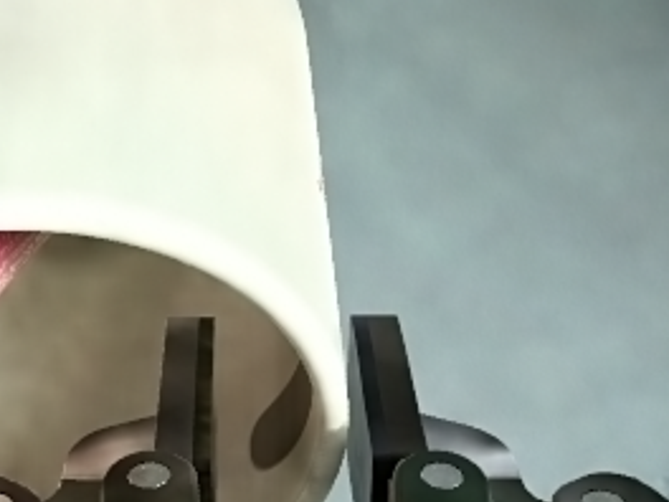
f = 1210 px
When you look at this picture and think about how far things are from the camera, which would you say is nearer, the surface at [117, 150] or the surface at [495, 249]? The surface at [117, 150]
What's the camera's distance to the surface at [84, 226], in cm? 13.8 cm
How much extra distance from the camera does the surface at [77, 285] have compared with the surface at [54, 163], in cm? 11.3 cm
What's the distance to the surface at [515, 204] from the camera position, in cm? 27.4 cm
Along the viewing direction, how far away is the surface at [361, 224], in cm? 27.4 cm
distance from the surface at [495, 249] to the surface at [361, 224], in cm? 3.2 cm
